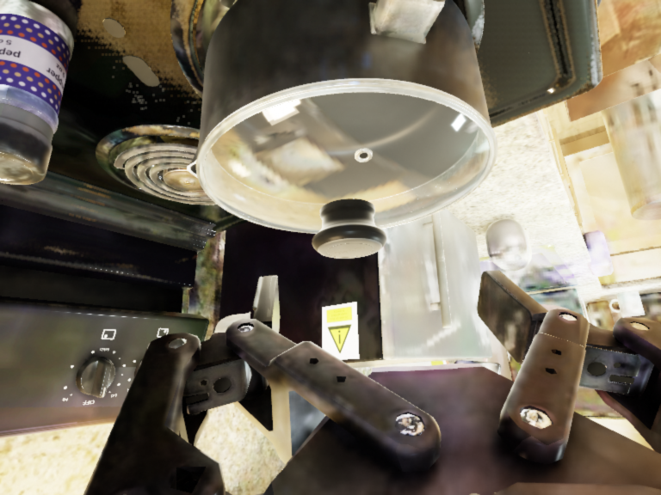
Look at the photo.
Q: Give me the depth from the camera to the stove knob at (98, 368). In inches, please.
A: 18.3 inches
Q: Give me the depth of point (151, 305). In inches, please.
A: 23.6 inches
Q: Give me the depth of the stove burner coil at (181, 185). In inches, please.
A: 18.0 inches
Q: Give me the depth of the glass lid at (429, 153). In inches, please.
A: 8.6 inches
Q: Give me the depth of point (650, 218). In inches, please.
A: 56.1 inches
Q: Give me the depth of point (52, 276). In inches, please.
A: 19.7 inches
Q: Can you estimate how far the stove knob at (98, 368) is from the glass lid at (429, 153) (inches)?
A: 18.5 inches
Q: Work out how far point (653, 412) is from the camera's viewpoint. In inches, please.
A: 4.4 inches
